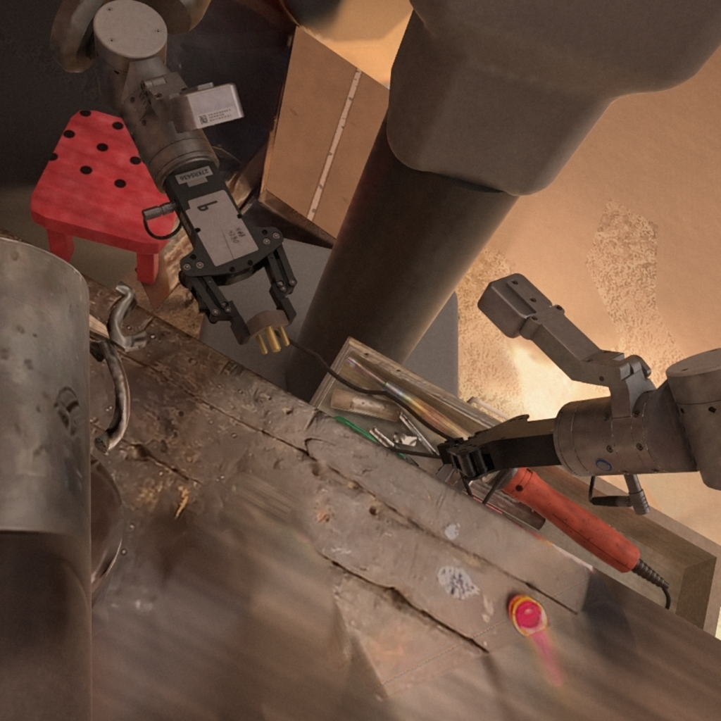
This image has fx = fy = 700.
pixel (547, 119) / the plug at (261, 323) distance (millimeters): 310
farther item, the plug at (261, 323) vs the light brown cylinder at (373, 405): light brown cylinder
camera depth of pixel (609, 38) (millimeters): 521
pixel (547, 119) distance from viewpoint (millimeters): 613
